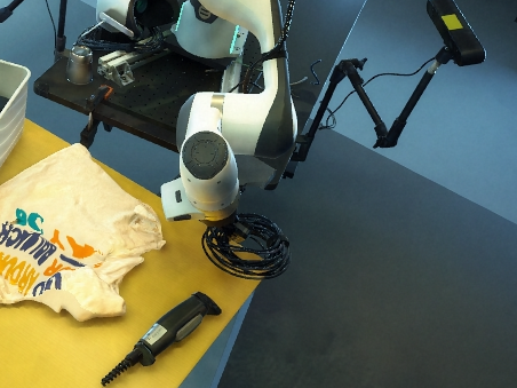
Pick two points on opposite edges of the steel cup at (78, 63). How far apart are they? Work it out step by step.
Actual span ~ 8.7 cm
Endpoints: (78, 45), (78, 84)
Apparent span = 84 - 45 = 39 px
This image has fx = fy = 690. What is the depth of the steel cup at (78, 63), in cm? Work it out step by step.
Distance = focal length * actual span / apparent span = 690 * 8.7 / 39 = 153.9 cm
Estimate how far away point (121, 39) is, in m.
1.711
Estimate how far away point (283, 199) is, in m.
2.759
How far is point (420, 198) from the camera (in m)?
2.918
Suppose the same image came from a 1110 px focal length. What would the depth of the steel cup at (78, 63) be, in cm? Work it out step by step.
Distance = focal length * actual span / apparent span = 1110 * 8.7 / 39 = 247.6 cm
